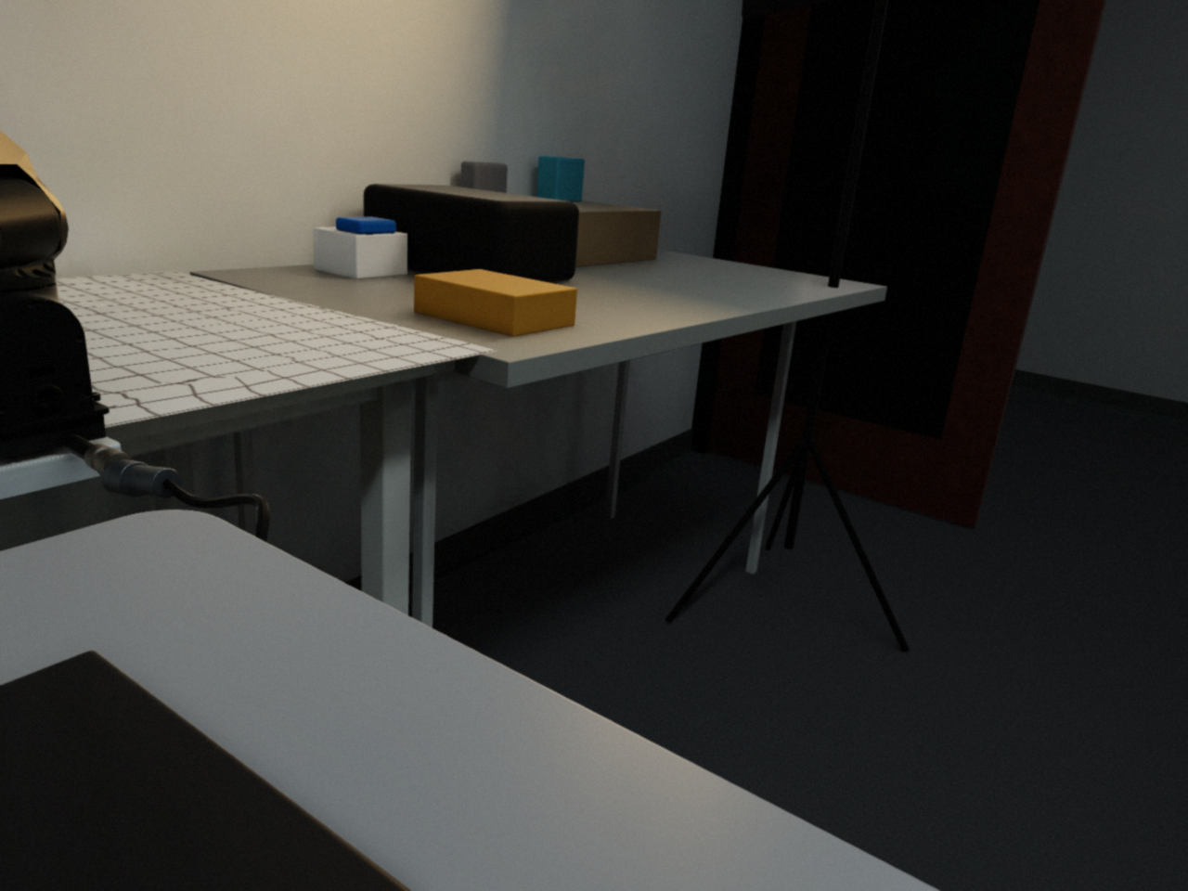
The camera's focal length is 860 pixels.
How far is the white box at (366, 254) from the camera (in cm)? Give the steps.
True size ≈ 15.3 cm
Opposite edges: (313, 250), (407, 258)
Size in the image = √((407 - 313)² + (258 - 250)²) = 94 px
Depth = focal length · true size / size in the image = 860 · 15.3 / 94 = 140.0 cm
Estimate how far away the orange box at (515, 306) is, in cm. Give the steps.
True size ≈ 22.1 cm
Opposite edges: (413, 286), (575, 318)
Size in the image = √((575 - 413)² + (318 - 286)²) = 165 px
Depth = focal length · true size / size in the image = 860 · 22.1 / 165 = 115.2 cm
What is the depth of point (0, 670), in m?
0.276
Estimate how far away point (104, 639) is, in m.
0.296
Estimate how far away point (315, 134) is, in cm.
148.7
